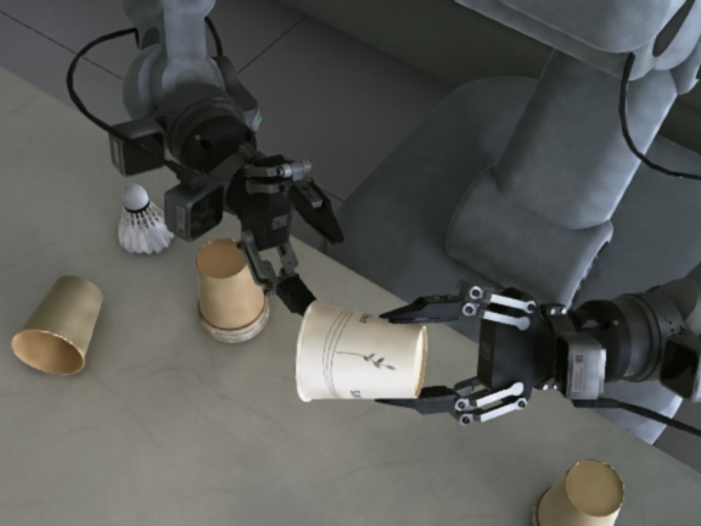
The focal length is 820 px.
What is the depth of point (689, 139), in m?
1.430
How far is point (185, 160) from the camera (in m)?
0.699
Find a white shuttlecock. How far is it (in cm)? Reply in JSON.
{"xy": [140, 242], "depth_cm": 92.7}
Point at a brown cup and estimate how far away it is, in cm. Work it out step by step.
Pixel: (62, 328)
Endpoints: (42, 371), (68, 275)
Apparent span = sqrt((68 - 42)^2 + (371 - 275)^2) = 99 px
Physical span ≈ 10.2 cm
Distance from the camera = focal length * physical span / apparent span = 820 * 10.2 / 99 = 84.5 cm
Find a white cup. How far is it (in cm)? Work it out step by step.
Pixel: (380, 369)
Endpoints: (357, 398), (364, 312)
Apparent span = sqrt((364 - 357)^2 + (398 - 312)^2) = 86 px
Physical span ≈ 6.1 cm
Distance from the camera = focal length * physical span / apparent span = 820 * 6.1 / 86 = 58.2 cm
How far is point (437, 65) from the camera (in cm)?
164.9
